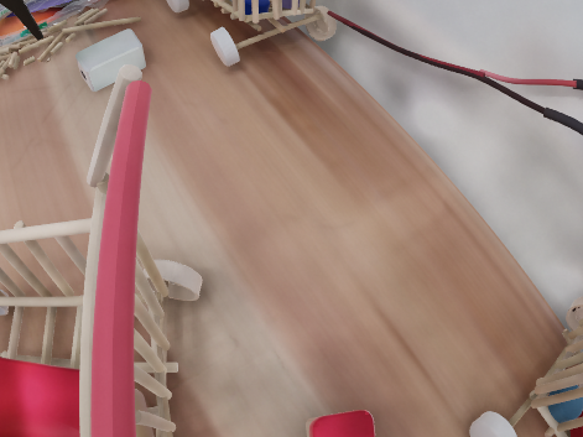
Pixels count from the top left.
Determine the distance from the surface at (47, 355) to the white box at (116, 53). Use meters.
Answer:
About 0.219 m.
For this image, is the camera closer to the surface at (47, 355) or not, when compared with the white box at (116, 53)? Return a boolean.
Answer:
True
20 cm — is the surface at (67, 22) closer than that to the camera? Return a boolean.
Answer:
False
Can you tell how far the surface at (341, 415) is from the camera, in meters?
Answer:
About 0.156 m.
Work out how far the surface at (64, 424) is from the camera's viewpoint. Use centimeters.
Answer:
About 11.0 cm.
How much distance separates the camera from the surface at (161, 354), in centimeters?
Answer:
About 15.8 cm.
